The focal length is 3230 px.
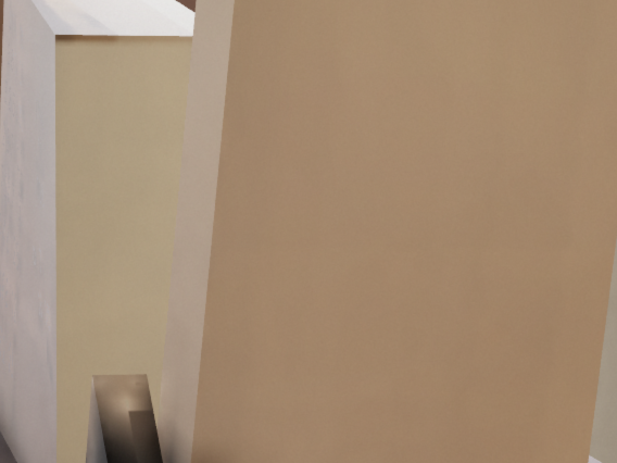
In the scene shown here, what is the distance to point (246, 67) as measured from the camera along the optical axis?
1.059m

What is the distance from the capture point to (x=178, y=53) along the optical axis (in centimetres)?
124.8

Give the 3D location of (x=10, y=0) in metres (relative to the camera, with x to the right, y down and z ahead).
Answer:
(-0.125, -0.097, 1.355)

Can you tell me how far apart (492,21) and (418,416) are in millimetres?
141

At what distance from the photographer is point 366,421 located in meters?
1.116

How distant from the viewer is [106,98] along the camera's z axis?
4.068 feet

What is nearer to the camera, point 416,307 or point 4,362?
point 416,307

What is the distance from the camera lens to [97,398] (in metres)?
1.121

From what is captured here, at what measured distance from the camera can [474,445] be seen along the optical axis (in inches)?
44.83

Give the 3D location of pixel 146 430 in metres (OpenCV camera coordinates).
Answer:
(-0.056, 0.069, 1.120)

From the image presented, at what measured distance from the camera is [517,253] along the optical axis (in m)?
1.125

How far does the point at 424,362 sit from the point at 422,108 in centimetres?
9.1

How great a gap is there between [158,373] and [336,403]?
18.0cm

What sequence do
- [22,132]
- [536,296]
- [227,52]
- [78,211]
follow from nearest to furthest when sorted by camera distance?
[227,52] < [536,296] < [78,211] < [22,132]

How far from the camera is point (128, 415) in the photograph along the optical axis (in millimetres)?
1121

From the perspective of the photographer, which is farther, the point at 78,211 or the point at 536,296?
the point at 78,211

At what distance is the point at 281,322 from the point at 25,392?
268mm
